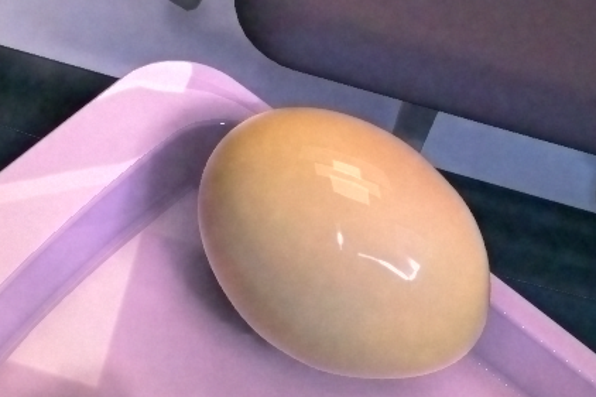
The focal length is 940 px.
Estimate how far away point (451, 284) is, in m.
0.152
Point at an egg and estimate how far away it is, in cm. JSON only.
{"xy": [297, 240], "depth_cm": 15.1}
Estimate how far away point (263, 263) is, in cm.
15.5
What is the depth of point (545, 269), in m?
0.209
